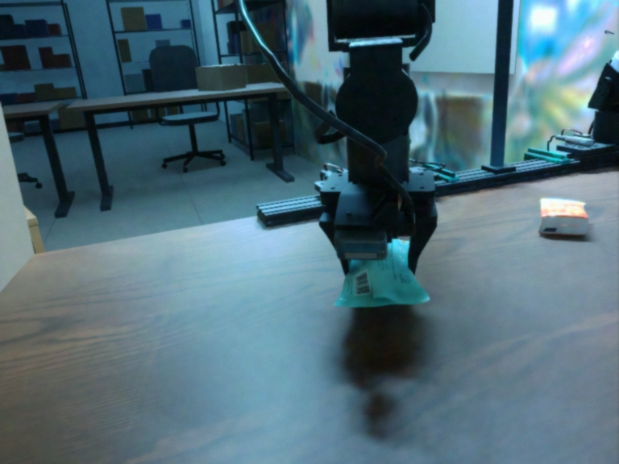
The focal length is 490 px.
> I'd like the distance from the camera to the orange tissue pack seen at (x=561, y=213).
62.4cm.
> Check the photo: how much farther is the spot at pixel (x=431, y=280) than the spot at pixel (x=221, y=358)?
11.0cm.
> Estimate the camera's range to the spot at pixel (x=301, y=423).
34.6cm.
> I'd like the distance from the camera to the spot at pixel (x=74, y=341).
47.0cm.
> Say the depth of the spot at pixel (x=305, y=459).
31.5cm.
